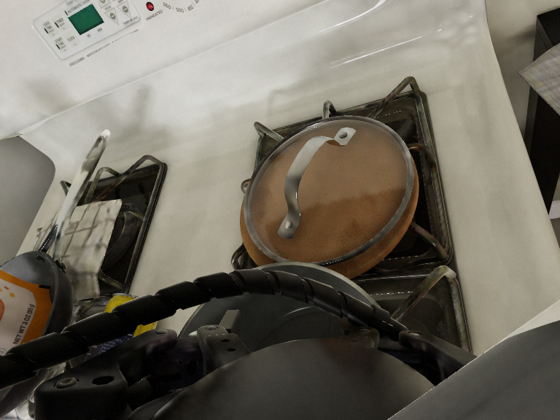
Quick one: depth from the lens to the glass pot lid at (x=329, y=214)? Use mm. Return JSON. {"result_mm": 312}
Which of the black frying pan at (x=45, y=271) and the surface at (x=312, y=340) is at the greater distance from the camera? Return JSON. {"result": "black frying pan at (x=45, y=271)"}
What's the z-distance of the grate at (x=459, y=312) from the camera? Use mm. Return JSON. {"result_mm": 286}
